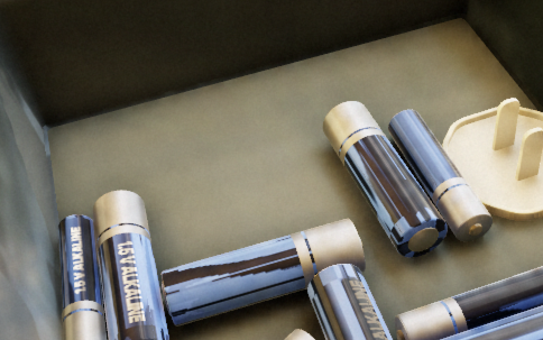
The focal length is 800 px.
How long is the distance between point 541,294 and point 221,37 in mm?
127

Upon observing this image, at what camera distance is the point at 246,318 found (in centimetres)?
20.0

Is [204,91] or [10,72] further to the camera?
[204,91]

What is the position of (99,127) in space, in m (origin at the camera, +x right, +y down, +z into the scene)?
(-0.055, -0.014, 0.255)

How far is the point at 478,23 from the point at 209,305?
0.454 feet

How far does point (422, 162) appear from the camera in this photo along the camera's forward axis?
8.57 inches

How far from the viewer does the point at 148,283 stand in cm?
19.5

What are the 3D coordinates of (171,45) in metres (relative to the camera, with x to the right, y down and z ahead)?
(-0.032, -0.039, 0.252)

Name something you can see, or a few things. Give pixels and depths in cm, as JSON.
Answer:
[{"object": "battery", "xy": [348, 332], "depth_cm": 17.8}, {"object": "socket cap", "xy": [531, 172], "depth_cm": 21.8}]

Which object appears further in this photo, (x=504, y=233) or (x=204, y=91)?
(x=204, y=91)

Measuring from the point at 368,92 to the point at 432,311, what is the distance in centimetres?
9.0

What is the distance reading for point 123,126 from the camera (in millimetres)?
254

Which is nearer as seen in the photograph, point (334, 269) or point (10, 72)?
point (334, 269)

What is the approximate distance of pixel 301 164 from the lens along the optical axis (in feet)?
0.768

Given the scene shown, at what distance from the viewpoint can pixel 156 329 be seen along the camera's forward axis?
0.186 metres

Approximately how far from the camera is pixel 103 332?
193 millimetres

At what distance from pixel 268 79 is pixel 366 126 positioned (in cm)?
5.2

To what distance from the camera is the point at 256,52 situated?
26.2 centimetres
